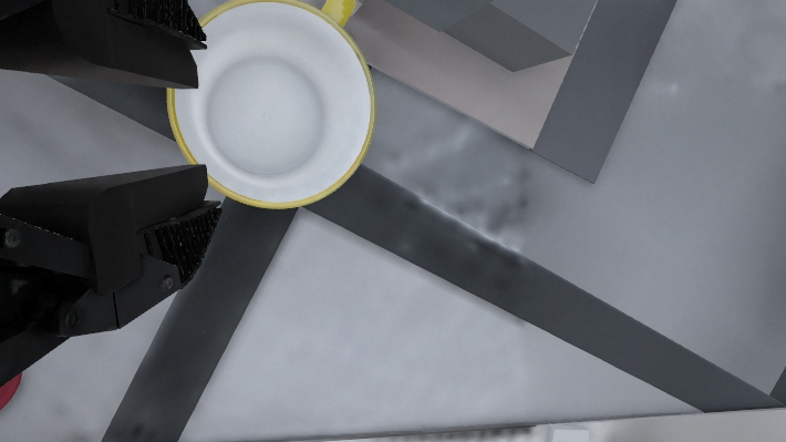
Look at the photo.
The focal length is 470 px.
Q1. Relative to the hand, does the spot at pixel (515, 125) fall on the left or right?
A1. right

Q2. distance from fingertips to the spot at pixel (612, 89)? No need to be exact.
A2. 34cm

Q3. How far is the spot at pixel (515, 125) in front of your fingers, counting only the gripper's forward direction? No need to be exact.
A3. 20cm

